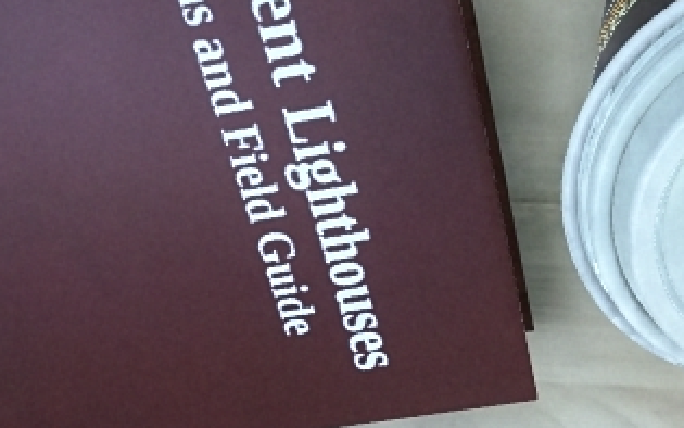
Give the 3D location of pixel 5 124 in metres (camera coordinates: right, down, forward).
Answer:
(-0.086, -0.022, 0.317)

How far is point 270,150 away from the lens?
311 mm

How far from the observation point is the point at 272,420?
0.351 m

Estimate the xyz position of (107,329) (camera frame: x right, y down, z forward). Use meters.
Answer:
(-0.066, 0.033, 0.342)

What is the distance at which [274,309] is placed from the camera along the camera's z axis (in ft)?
1.092

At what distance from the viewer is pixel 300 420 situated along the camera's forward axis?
0.349 meters

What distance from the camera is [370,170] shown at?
0.311 m

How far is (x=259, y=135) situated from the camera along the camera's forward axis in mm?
310

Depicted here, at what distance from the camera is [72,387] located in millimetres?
353

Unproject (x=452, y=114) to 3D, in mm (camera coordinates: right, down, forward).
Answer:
(28, -25, 301)

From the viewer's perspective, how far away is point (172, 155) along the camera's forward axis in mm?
315

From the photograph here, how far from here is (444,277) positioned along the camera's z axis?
0.322 m
